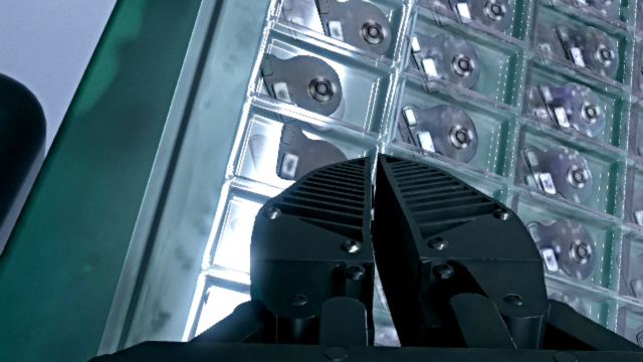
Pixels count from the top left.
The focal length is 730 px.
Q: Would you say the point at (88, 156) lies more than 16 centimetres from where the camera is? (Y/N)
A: Y
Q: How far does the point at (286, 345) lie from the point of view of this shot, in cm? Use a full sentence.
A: From the lens, the point at (286, 345) is about 7.9 centimetres away.
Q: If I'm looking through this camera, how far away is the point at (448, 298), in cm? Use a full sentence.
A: From the viewpoint of this photo, the point at (448, 298) is 13.1 centimetres away.
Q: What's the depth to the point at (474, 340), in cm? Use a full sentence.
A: The point at (474, 340) is at a depth of 10.3 centimetres.
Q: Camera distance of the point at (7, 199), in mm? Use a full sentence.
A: Looking through the camera, the point at (7, 199) is about 648 millimetres away.
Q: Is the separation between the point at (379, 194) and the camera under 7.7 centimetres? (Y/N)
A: N
